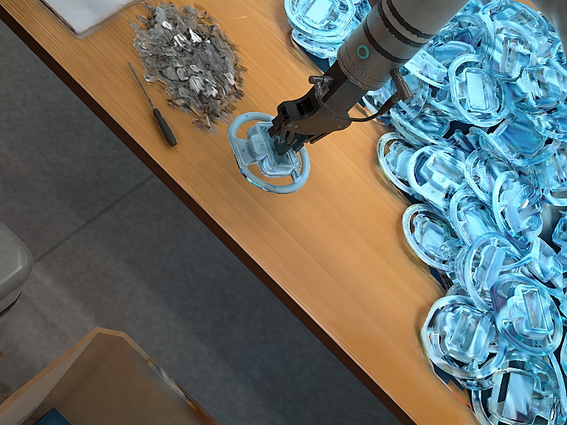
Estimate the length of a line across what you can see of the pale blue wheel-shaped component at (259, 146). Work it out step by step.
Real size ≈ 10.6 cm
Endpoints: (232, 120), (301, 187)
Apparent size = sqrt((301 - 232)^2 + (187 - 120)^2) = 96 px
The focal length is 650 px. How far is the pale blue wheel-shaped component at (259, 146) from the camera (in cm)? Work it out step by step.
Depth = focal length * real size / apparent size = 650 * 10.6 / 96 = 71.8 cm
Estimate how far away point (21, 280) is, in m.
1.038
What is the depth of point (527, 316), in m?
0.783
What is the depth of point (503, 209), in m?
0.843
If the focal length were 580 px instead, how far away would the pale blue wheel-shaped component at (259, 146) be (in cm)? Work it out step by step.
Depth = focal length * real size / apparent size = 580 * 10.6 / 96 = 64.0 cm
